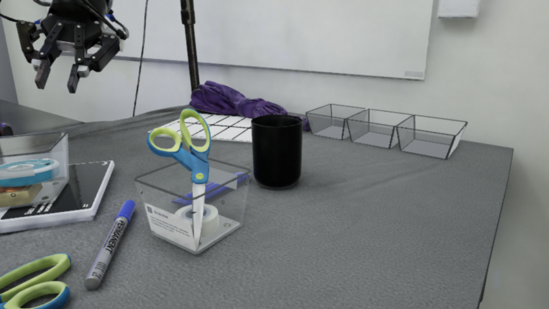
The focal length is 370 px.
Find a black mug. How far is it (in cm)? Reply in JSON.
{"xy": [283, 149], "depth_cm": 55.5}
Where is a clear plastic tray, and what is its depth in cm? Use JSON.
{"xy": [342, 125], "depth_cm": 81.2}
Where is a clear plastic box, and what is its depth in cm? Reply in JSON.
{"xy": [14, 181], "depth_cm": 46.3}
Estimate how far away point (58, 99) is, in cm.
196.2
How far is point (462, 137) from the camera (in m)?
0.844
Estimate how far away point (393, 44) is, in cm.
88.2
